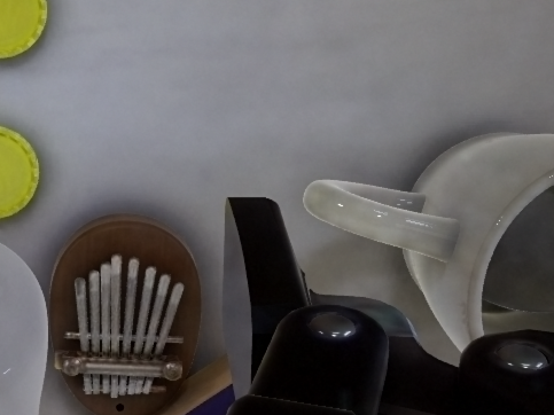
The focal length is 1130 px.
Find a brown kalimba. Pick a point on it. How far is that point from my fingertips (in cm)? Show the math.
Where the fingertips would meet: pixel (69, 254), depth ≈ 16.8 cm
Brown kalimba: pixel (117, 360), depth ≈ 37.8 cm
Ahead = object depth − fingertip depth = 37.8 − 16.8 = 21.0 cm
Right of the fingertips ≈ 0.6 cm
Down from the fingertips ≈ 4.9 cm
Distance = √(ahead² + right² + down²) = √(21.0² + 0.6² + 4.9²) = 21.6 cm
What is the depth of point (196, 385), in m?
0.394
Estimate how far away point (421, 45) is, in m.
0.387
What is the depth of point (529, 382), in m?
0.109
